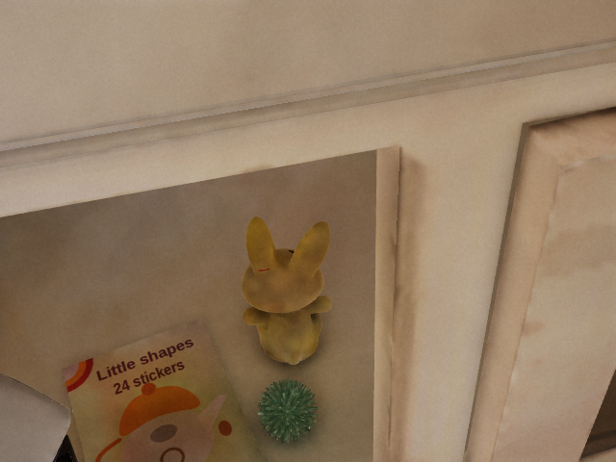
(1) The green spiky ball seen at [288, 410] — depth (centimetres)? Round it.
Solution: Approximately 46 cm.
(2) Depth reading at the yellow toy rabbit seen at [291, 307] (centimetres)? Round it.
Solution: Approximately 49 cm.
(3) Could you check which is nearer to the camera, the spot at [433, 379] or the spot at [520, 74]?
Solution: The spot at [520, 74].
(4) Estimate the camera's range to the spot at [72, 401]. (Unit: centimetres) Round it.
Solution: Approximately 51 cm.
